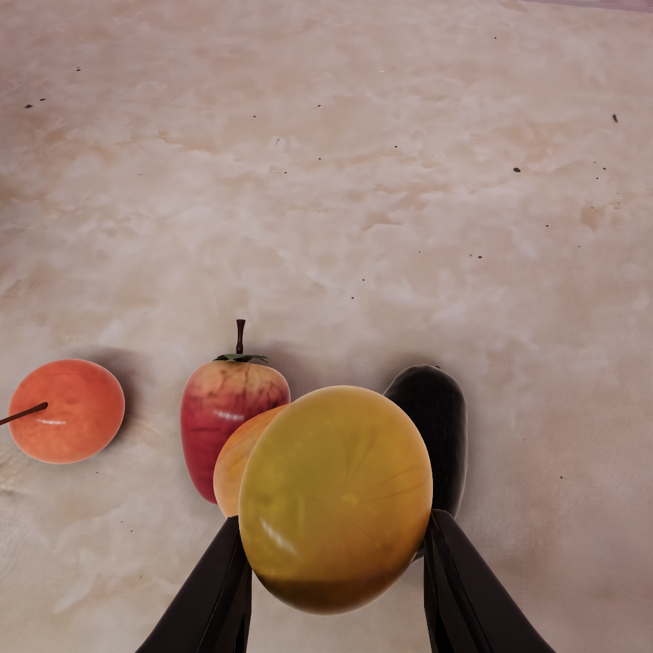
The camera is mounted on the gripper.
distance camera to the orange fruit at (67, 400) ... 7.7 in
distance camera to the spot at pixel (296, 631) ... 7.5 in
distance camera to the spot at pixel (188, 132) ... 12.7 in
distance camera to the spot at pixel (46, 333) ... 10.0 in
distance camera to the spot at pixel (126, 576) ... 7.9 in
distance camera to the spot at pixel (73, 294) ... 10.4 in
